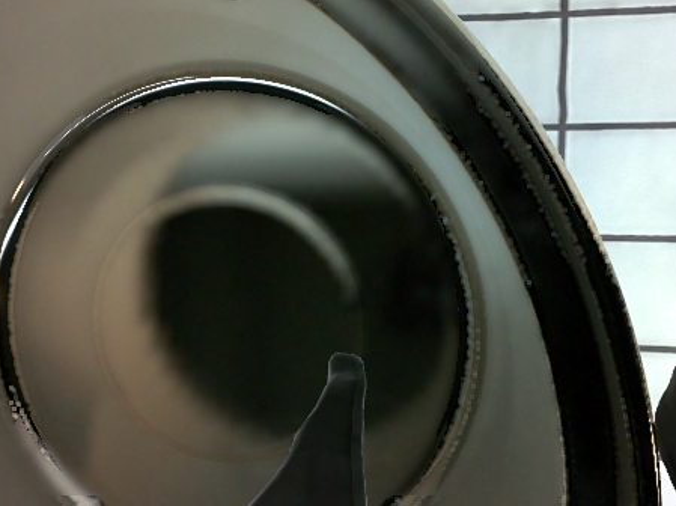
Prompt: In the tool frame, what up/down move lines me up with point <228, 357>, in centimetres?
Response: down by 4.8 centimetres

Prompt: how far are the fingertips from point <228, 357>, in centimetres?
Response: roughly 13.0 centimetres

